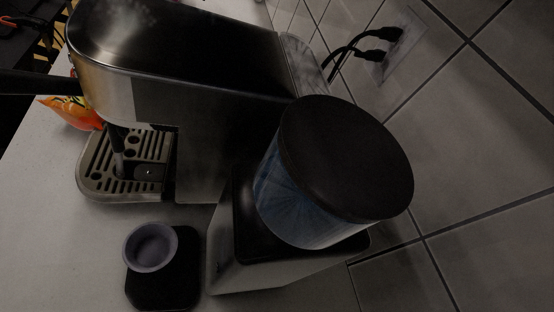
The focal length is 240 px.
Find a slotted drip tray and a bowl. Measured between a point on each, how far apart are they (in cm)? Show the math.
Slotted drip tray: at (87, 163), depth ≈ 40.0 cm
Bowl: at (158, 251), depth ≈ 38.8 cm
Gap in the image plane ≈ 19.3 cm
Depth gap = 40.0 − 38.8 = 1.2 cm
Distance = √(gap in the image plane² + depth gap²) = √(19.3² + 1.2²) = 19.3 cm
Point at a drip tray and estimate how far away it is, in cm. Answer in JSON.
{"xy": [88, 194], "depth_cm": 37.6}
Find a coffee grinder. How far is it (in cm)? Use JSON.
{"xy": [284, 227], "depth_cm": 19.6}
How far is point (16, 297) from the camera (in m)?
0.32
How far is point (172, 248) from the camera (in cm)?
37.9
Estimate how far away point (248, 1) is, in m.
1.10
